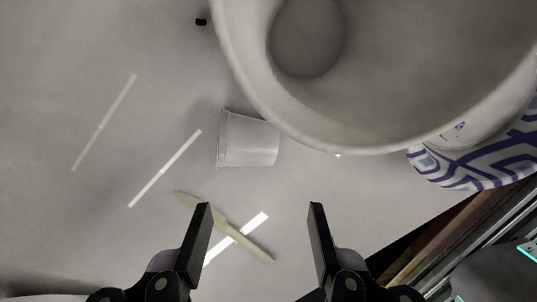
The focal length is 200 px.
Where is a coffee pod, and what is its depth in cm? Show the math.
Pixel: (252, 135)
Endpoints: (217, 137), (279, 143)
Apparent span = √((279 − 217)² + (143 − 137)²) = 62 px
Physical span ≈ 4.6 cm
Distance = focal length × physical span / apparent span = 200 × 4.6 / 62 = 14.8 cm
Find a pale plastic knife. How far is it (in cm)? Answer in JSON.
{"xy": [241, 236], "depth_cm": 22.8}
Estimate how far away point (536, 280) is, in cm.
31.6
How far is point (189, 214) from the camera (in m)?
0.218
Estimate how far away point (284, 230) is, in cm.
23.0
